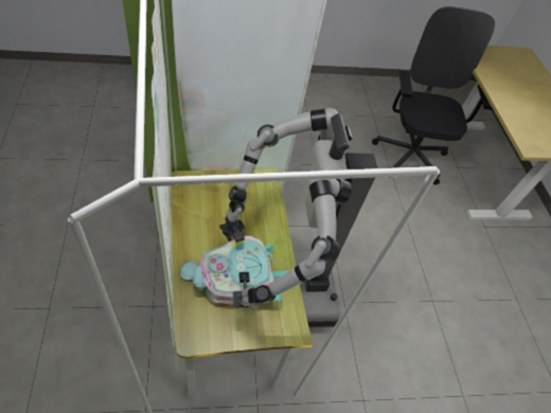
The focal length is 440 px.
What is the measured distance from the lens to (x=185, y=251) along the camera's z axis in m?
2.068

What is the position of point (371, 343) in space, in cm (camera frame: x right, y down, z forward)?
(58.3, 83.6, 270.0)

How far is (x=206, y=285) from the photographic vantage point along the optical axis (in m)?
1.898

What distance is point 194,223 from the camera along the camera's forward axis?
2170mm

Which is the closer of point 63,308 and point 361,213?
point 63,308

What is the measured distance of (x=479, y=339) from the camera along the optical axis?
2818 mm

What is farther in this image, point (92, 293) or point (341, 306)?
point (341, 306)

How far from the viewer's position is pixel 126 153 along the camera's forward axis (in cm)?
337.9

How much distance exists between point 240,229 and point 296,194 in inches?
55.42

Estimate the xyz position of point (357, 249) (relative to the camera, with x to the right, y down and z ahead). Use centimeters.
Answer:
(57.2, 30.1, 311.7)

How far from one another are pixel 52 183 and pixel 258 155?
194.0 centimetres

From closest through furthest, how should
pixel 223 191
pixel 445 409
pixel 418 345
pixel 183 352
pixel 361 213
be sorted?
pixel 183 352
pixel 223 191
pixel 445 409
pixel 418 345
pixel 361 213

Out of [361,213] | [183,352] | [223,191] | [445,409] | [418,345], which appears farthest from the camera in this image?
[361,213]

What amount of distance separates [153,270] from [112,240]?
0.357 meters

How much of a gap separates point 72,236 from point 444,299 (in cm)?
249.0

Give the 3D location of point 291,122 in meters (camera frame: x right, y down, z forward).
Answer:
(0.067, -0.347, 1.854)

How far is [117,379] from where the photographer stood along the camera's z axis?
2364mm

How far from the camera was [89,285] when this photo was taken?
2677mm

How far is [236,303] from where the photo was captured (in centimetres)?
177.3

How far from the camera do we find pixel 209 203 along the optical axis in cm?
225.8

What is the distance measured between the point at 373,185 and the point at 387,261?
0.682m

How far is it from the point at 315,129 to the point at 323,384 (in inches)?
58.56

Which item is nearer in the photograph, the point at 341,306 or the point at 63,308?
the point at 63,308
